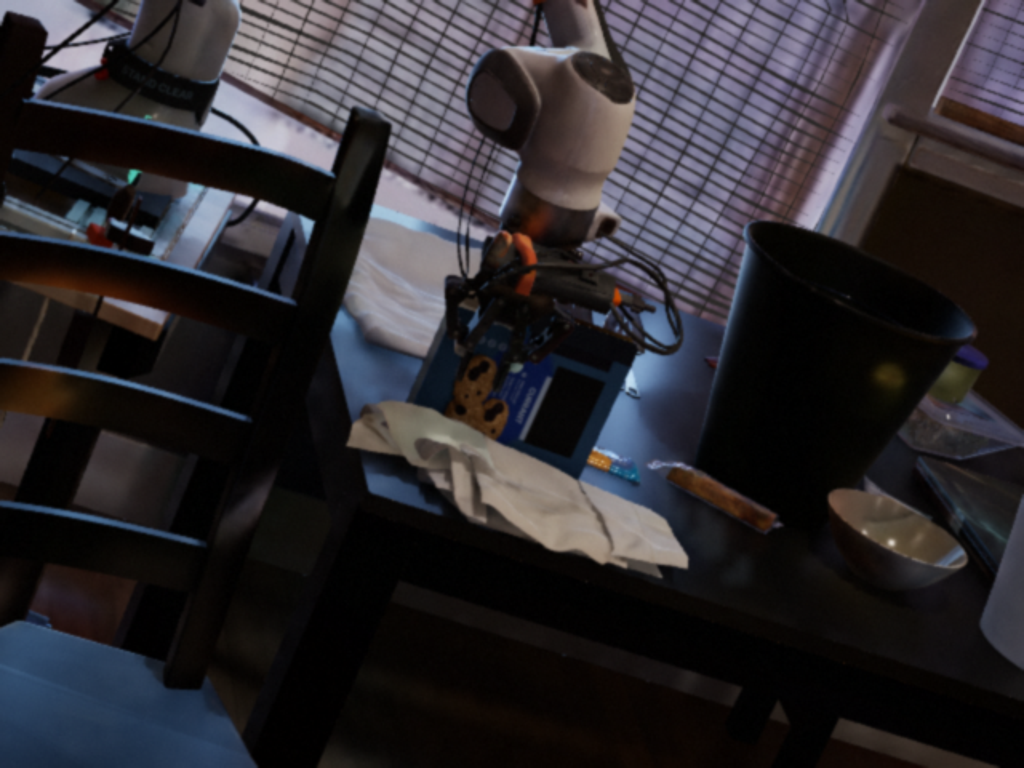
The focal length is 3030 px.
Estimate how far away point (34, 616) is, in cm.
394.0
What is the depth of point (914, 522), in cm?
335.8
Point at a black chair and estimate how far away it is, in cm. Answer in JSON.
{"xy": [90, 682], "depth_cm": 302.1}
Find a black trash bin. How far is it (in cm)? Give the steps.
Pixel: (823, 402)
Edges: (728, 322), (898, 431)
Span in the image = sqrt((898 - 728)^2 + (431 - 322)^2) = 202 px
Real span: about 22.1 cm
Distance = focal length * real span / span in the image = 3030 * 22.1 / 202 = 331.5 cm
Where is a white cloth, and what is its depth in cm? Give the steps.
Pixel: (485, 495)
Edges: (416, 451), (674, 566)
Span in the image = sqrt((674 - 416)^2 + (566 - 451)^2) = 282 px
Real span: about 28.2 cm
Distance = focal length * real span / span in the image = 3030 * 28.2 / 282 = 303.0 cm
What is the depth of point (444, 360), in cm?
311.2
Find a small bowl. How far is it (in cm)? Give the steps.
Pixel: (884, 525)
Edges: (829, 516), (948, 575)
Span in the image = sqrt((948 - 829)^2 + (575 - 516)^2) = 133 px
Real span: about 14.2 cm
Distance = focal length * real span / span in the image = 3030 * 14.2 / 133 = 323.5 cm
